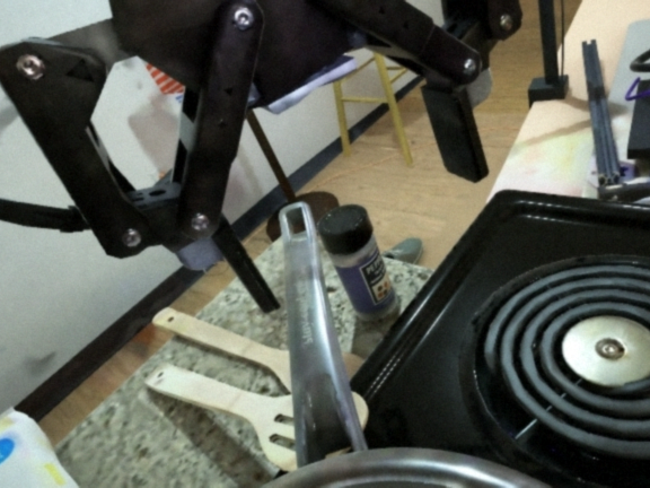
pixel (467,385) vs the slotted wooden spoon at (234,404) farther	the slotted wooden spoon at (234,404)
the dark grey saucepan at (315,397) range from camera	21.4 centimeters
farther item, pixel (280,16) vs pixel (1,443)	pixel (1,443)
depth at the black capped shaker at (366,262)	42.4 centimeters
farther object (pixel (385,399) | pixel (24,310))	pixel (24,310)
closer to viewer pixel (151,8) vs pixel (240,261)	pixel (151,8)
